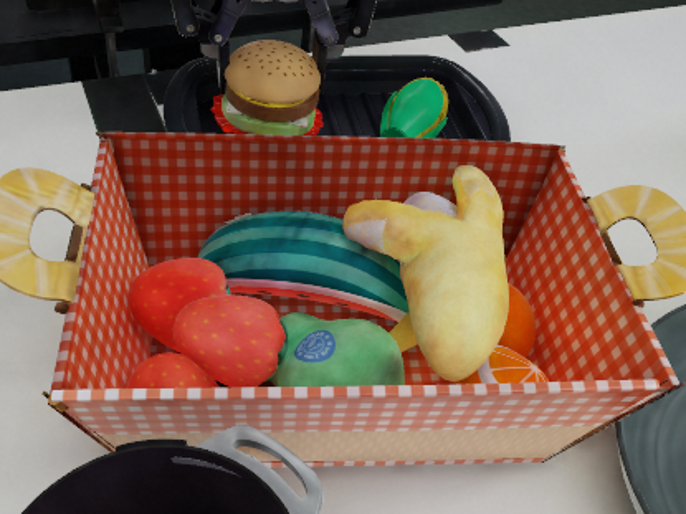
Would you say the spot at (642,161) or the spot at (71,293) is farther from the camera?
spot at (642,161)
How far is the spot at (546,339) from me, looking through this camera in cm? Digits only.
42.0
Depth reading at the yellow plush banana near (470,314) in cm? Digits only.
36.5
